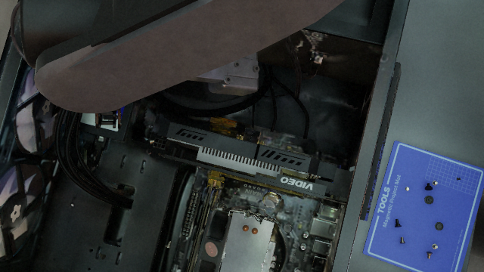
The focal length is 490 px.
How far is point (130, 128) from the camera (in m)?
0.607
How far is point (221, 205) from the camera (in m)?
0.570
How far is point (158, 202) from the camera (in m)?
0.594
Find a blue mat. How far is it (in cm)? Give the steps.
Pixel: (454, 233)
Edge pixels: (377, 198), (473, 225)
Size in the image = √((473 - 377)² + (225 - 198)²) = 100 px
Real size ≈ 11.3 cm
Depth = focal length · real size / size in the image = 490 · 11.3 / 100 = 55.4 cm
